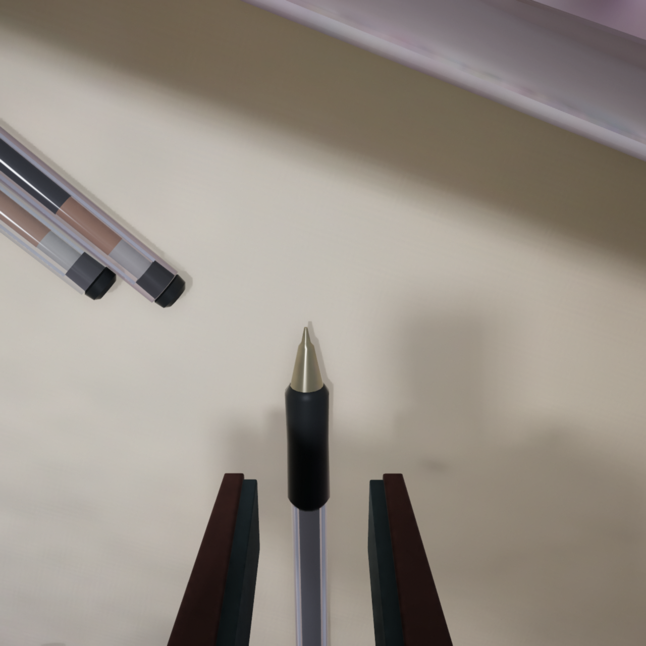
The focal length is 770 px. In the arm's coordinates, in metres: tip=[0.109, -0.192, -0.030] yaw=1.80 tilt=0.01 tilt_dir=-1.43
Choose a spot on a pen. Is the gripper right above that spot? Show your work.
Pen: at (307, 514)
Going straight down, the gripper lands at: (315, 446)
Gap right in the picture ≈ -0.003 m
Gap up in the picture ≈ -0.022 m
Picture right, in the arm's axes = (cos(yaw), sin(yaw)) = (cos(1.80), sin(1.80)) = (-0.227, 0.974)
Picture up, in the arm's axes = (-sin(yaw), cos(yaw)) = (-0.974, -0.227)
Move = gap right × picture right + gap up × picture up = -0.003 × (-0.227, 0.974) + (-0.022) × (-0.974, -0.227) = (0.022, 0.002) m
Goal = tip + move = (0.109, -0.192) + (0.022, 0.002) = (0.131, -0.190) m
Distance to move = √(0.022² + 0.002²) = 0.022 m
Lined up (within 0.02 m)? 0.022 ≥ 0.02, so no
